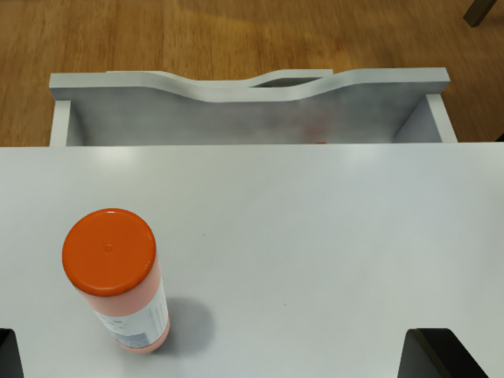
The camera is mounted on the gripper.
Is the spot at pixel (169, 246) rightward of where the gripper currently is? No
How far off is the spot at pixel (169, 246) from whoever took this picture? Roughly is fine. Around 24 centimeters
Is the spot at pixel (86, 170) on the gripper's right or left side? Left
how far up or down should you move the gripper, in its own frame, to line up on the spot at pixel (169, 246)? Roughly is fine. Down 5 centimeters
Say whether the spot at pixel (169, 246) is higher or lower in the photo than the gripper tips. Higher
